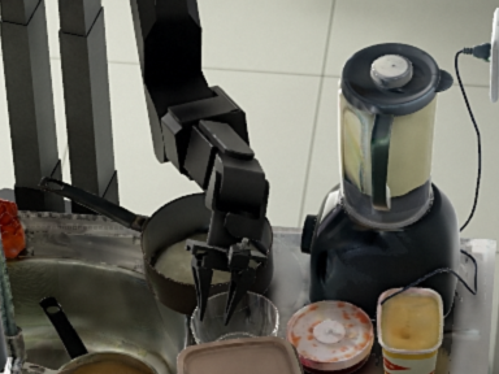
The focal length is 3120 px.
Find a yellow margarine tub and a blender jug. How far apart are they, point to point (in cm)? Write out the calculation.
Yellow margarine tub: at (403, 317), depth ≈ 427.7 cm
Blender jug: at (402, 191), depth ≈ 422.9 cm
Difference in the image plane ≈ 17.0 cm
Depth difference = 427.7 − 422.9 = 4.8 cm
Distance = √(difference in the image plane² + depth difference²) = √(17.0² + 4.8²) = 17.7 cm
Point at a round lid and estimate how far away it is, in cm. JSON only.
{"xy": [339, 352], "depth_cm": 428.9}
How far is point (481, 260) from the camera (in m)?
4.46
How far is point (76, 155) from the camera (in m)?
4.81
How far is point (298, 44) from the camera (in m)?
6.06
